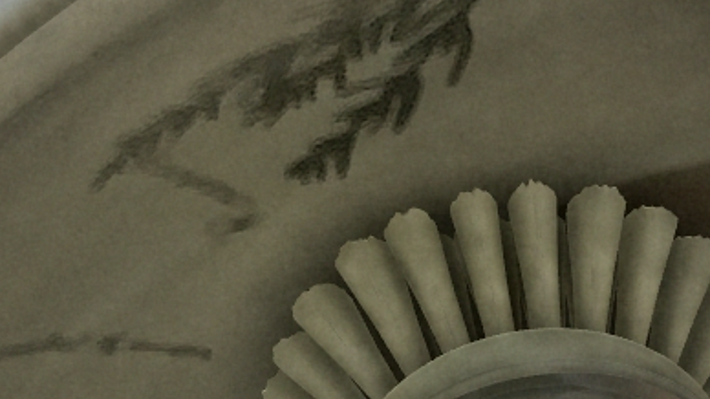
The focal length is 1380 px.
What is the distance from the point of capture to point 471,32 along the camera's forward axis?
0.17 meters

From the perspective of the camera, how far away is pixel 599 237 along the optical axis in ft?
0.59

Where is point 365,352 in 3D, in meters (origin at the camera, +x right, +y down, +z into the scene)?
(0.001, 0.021, 0.185)

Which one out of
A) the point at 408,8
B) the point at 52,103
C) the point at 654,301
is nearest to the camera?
the point at 52,103

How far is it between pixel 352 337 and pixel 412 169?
0.080 feet

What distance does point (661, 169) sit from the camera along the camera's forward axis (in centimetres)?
19.3

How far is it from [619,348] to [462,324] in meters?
0.02

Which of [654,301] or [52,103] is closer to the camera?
[52,103]

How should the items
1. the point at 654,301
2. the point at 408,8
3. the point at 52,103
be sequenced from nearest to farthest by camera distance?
the point at 52,103 → the point at 408,8 → the point at 654,301

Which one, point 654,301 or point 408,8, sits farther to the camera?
point 654,301

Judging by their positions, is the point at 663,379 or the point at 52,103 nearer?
the point at 52,103

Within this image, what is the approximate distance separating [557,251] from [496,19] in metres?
0.03

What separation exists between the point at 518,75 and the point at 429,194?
0.02 m

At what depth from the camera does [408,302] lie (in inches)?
7.25

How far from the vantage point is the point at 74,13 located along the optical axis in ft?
0.38

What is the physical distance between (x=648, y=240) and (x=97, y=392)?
3.20 inches

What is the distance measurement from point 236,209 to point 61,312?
0.088 feet

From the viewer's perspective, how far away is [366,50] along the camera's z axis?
0.17m

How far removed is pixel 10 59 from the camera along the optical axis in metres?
0.12

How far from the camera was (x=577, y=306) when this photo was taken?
180mm

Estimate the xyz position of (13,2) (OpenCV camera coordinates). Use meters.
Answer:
(-0.027, -0.016, 0.111)

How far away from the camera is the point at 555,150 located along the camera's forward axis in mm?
190

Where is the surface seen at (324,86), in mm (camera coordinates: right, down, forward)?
(-4, -14, 169)
